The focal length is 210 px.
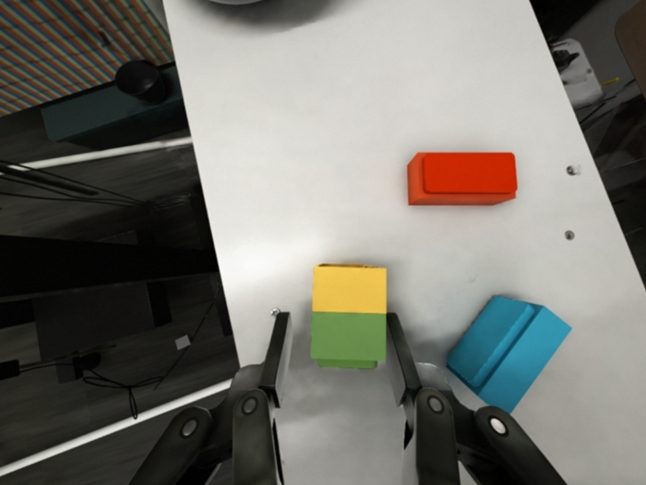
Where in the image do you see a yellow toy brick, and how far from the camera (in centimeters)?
(363, 295), 8.9 centimeters

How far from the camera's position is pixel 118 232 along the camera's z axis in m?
1.033

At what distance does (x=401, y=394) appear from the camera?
3.49 inches

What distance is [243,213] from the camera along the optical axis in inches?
6.29

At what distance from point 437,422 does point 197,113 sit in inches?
9.29

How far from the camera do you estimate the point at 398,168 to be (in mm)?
159

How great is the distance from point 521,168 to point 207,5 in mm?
287

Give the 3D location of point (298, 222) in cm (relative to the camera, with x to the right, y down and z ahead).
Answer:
(-1.8, -1.6, 15.8)

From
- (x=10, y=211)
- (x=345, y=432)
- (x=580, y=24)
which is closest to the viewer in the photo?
(x=345, y=432)

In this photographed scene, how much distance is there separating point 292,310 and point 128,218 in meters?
1.288

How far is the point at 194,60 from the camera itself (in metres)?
0.171

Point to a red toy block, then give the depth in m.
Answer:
(473, 183), 0.131 m

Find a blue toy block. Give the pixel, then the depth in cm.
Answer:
(521,354), 11.5 cm

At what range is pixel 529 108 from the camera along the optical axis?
0.159m

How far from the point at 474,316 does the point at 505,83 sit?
0.603 feet

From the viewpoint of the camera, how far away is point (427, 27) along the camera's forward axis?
16.7 cm

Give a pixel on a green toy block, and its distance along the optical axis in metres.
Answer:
(347, 338), 0.088 metres

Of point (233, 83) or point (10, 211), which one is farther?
point (10, 211)

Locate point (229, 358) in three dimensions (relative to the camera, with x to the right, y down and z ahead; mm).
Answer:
(-426, 530, 973)

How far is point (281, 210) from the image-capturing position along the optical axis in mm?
159

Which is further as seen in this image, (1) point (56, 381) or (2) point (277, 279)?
(1) point (56, 381)

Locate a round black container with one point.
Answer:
(148, 83)
